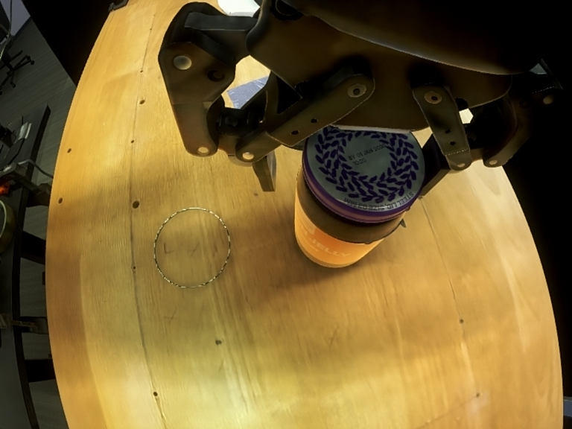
Give the depth of the spot at pixel (47, 246) relative to the camera. 9.9 in.
Tell me how far it is between the spot at pixel (519, 132) and the spot at pixel (416, 120). 1.9 in.
What distance is the spot at pixel (378, 314) from the camera at? 8.8 in.
Estimate the distance from the camera to the spot at pixel (362, 249). 6.7 in.
